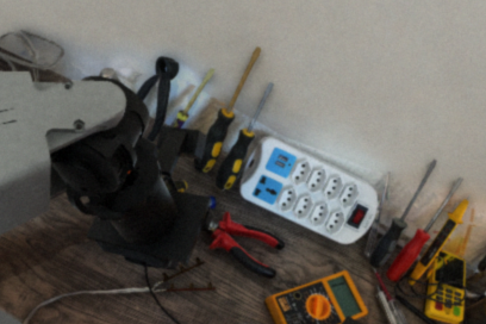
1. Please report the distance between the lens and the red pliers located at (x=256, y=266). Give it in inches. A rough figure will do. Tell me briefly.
Roughly 23 in from the viewpoint.
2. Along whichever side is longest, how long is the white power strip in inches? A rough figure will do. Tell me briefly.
Best guess, 8 in.
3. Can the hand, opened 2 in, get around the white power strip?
No
